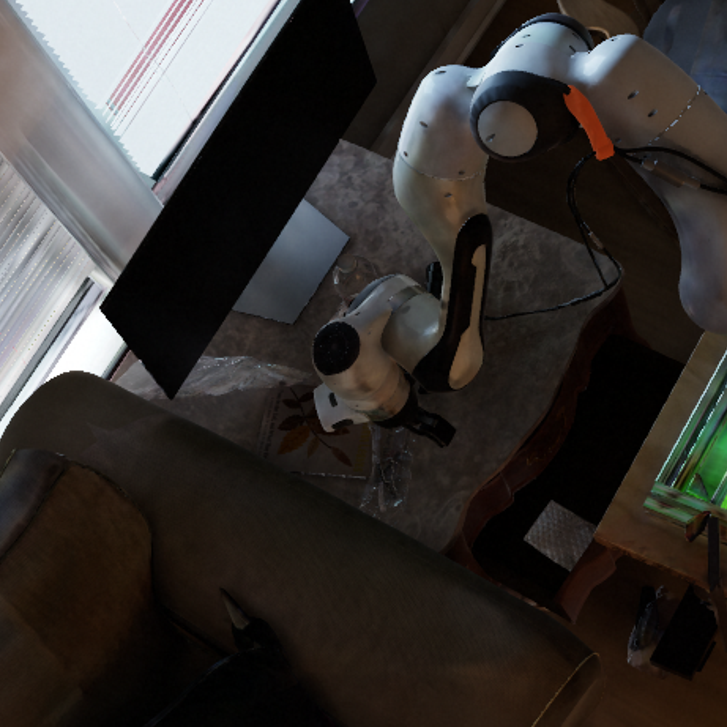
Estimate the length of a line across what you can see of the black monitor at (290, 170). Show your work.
Physical size ≈ 60.6 cm
Endpoints: (154, 380), (367, 53)
Size in the image = √((367 - 154)² + (380 - 53)²) = 390 px
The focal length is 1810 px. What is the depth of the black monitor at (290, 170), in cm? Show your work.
Depth = focal length · physical size / size in the image = 1810 · 60.6 / 390 = 281.2 cm
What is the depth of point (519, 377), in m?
2.720
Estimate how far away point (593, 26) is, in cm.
273.5
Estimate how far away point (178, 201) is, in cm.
252.5
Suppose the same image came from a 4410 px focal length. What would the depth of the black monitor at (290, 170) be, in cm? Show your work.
Depth = focal length · physical size / size in the image = 4410 · 60.6 / 390 = 685.2 cm
